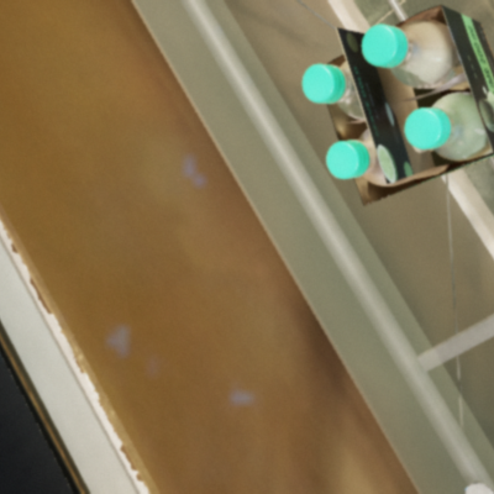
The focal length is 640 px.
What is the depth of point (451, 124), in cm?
40.8
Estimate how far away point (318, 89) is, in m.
0.430
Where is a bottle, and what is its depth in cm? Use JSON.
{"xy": [468, 119], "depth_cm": 43.5}
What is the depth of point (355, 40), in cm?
43.6
